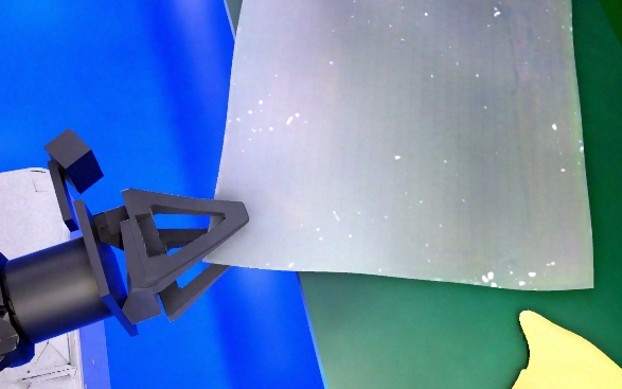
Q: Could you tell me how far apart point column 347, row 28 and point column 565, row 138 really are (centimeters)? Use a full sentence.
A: The segment joining point column 347, row 28 and point column 565, row 138 has a length of 18.7 cm.
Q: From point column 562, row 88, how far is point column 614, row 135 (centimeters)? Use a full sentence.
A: Measured in 3D, the distance from point column 562, row 88 to point column 614, row 135 is 5.3 cm.
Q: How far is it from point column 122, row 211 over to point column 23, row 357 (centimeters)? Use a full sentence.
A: A string stretched from point column 122, row 211 to point column 23, row 357 would measure 10.8 cm.
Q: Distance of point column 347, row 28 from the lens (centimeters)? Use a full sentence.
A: The estimated depth of point column 347, row 28 from the camera is 55.7 cm.
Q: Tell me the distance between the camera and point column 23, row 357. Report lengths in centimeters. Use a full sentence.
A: Along the camera's viewing axis, point column 23, row 357 is 44.1 cm out.
